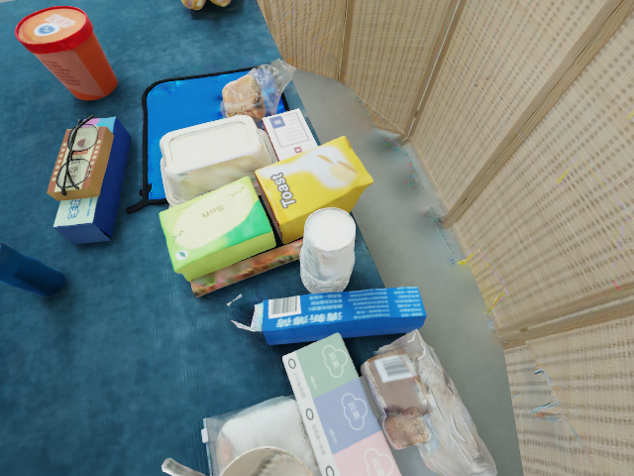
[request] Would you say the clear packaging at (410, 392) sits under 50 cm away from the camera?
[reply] yes
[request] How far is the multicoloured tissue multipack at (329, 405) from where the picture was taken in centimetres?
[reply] It's 32.9 cm away.
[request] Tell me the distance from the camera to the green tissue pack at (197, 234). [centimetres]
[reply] It's about 39.7 cm away.
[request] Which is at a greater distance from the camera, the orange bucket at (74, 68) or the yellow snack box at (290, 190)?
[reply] The orange bucket is more distant.
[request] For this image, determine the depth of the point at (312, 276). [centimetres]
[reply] I'd say 37.5 cm.
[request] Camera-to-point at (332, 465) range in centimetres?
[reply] Close to 30.5 cm.
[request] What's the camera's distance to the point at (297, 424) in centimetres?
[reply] It's 35.6 cm away.
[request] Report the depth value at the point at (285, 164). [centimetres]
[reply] The camera is 44.9 cm from the point at (285, 164).
